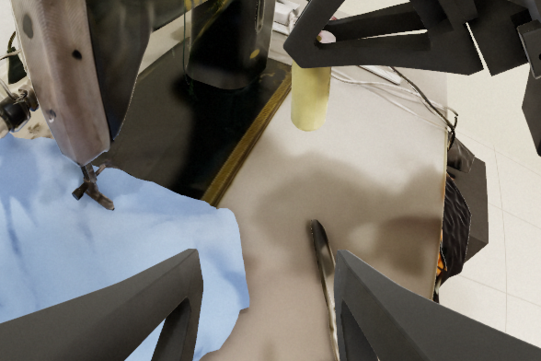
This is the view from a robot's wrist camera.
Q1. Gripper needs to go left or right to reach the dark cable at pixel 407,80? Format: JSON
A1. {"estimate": "right"}

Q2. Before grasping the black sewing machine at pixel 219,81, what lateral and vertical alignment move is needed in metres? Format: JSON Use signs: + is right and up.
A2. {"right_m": -0.075, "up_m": 0.016}

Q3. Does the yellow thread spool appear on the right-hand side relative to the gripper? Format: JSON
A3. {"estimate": true}

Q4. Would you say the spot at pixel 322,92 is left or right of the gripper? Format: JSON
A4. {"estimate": "right"}

